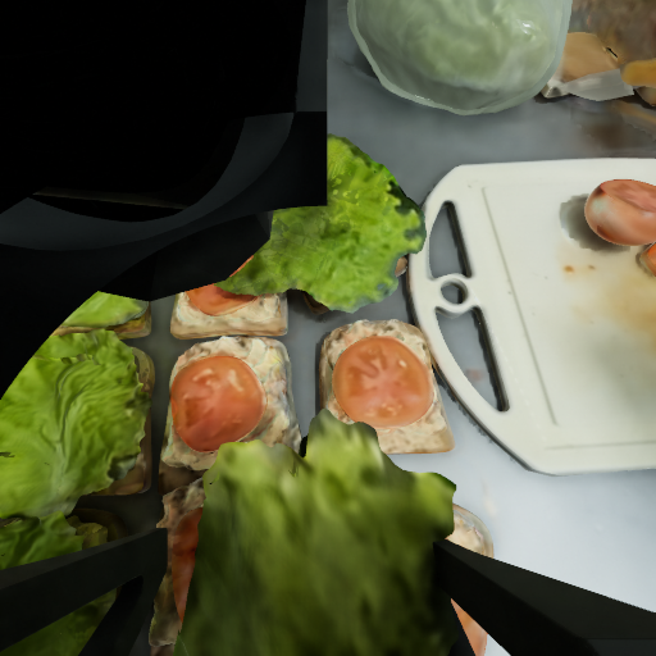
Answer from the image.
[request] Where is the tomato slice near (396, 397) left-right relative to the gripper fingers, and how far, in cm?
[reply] About 5.7 centimetres right.
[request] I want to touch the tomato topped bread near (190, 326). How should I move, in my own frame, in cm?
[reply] 9.2 centimetres left, 7.5 centimetres up and 14.3 centimetres forward in the gripper frame.
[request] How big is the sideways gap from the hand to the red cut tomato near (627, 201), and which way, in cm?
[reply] 24.0 centimetres right, roughly.
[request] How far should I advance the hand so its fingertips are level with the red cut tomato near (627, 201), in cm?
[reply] About 14.4 centimetres, forward only.
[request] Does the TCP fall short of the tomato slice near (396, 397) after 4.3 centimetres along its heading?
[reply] Yes
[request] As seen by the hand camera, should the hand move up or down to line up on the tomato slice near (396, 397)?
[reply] Up, in the camera frame.
